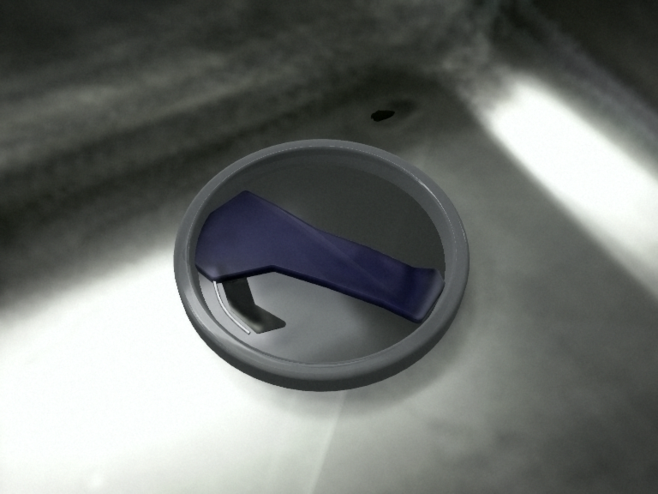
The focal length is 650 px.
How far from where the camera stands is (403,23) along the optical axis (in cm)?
27.2

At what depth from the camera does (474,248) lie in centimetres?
21.2

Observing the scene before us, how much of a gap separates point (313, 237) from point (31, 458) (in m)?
0.100

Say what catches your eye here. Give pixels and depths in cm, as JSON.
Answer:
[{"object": "round disc", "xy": [314, 283], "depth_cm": 19.7}]

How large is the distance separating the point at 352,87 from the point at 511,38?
0.065 m

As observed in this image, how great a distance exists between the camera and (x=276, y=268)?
0.198 meters

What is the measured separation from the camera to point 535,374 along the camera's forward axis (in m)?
0.185

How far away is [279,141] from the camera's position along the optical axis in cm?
24.2

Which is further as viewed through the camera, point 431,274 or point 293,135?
point 293,135

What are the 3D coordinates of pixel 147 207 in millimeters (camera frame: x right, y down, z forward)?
(-62, -14, 222)

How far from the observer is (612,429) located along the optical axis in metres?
0.176

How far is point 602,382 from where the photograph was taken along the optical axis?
0.603ft

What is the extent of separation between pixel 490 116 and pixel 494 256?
0.216ft

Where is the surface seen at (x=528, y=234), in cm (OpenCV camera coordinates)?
(6.6, -0.4, 21.6)

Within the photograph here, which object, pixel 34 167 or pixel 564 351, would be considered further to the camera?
pixel 34 167

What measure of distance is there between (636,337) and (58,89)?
0.210 m

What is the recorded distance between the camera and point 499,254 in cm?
21.1
